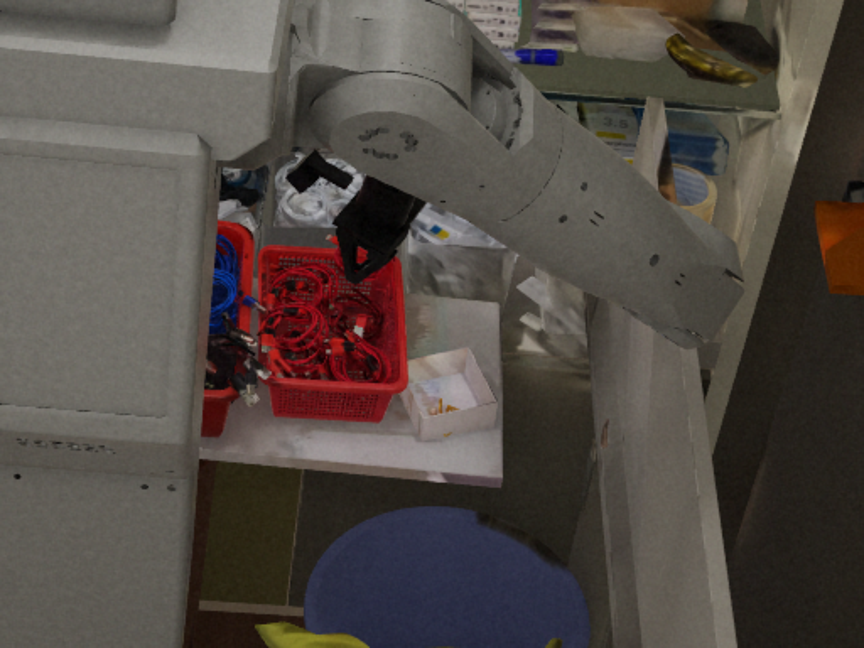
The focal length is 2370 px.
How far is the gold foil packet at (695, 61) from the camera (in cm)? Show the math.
Real size ≈ 10.4 cm
Edges: (664, 45), (743, 87)
Apparent size = √((743 − 664)² + (87 − 45)²) = 89 px
Distance = focal length × real size ÷ apparent size = 2370 × 10.4 ÷ 89 = 276.9 cm
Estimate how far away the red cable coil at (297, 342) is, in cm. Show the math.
Real size ≈ 7.1 cm
Edges: (269, 312), (313, 359)
Apparent size = √((313 − 269)² + (359 − 312)²) = 64 px
Distance = focal length × real size ÷ apparent size = 2370 × 7.1 ÷ 64 = 262.9 cm
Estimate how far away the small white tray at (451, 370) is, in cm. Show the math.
Real size ≈ 9.6 cm
Edges: (403, 403), (489, 385)
Apparent size = √((489 − 403)² + (403 − 385)²) = 88 px
Distance = focal length × real size ÷ apparent size = 2370 × 9.6 ÷ 88 = 258.5 cm
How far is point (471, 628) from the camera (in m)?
3.060
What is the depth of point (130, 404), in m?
1.665
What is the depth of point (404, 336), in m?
2.577
